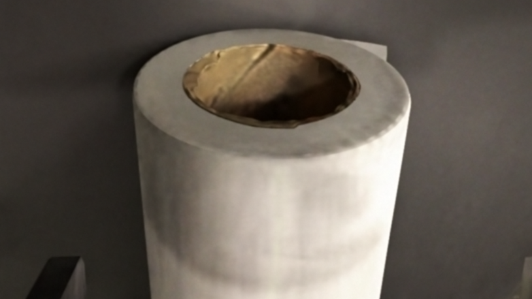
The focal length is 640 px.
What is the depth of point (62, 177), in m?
0.200
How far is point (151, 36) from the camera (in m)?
0.178
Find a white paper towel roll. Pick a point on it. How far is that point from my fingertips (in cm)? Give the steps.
Where the fingertips would meet: at (297, 263), depth ~ 13.8 cm
White paper towel roll: at (232, 292), depth ~ 14.1 cm
Ahead = object depth - fingertip depth = 14.1 - 13.8 = 0.3 cm
Right of the fingertips ~ -1.4 cm
Down from the fingertips ~ 0.7 cm
Distance = sqrt(ahead**2 + right**2 + down**2) = sqrt(0.3**2 + (-1.4)**2 + 0.7**2) = 1.6 cm
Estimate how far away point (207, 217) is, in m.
0.133
